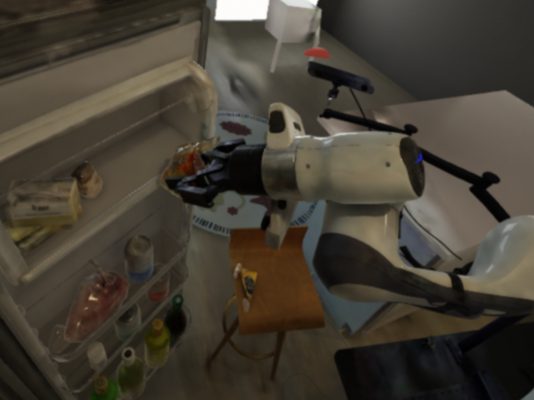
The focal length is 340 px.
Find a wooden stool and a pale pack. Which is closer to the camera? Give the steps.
Wooden stool: at (279, 294), depth ≈ 139.9 cm
Pale pack: at (52, 203), depth ≈ 43.8 cm
Depths: 43.8 < 139.9
Answer: pale pack
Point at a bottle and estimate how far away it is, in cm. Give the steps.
Position in the image: (131, 368)
Endpoints: (116, 373), (144, 373)
Size in the image = 144 − 116 = 28 px
Actual size ≈ 7.7 cm
Distance from the camera = focal length × actual size / size in the image = 340 × 7.7 / 28 = 93.5 cm
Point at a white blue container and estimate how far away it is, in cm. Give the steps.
Position in the image: (138, 267)
Endpoints: (124, 258), (153, 258)
Size in the image = 153 − 124 = 29 px
Actual size ≈ 6.5 cm
Distance from the camera = focal length × actual size / size in the image = 340 × 6.5 / 29 = 76.2 cm
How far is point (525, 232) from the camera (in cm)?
42.2
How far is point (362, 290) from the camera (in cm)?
38.8
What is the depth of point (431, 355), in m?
1.088
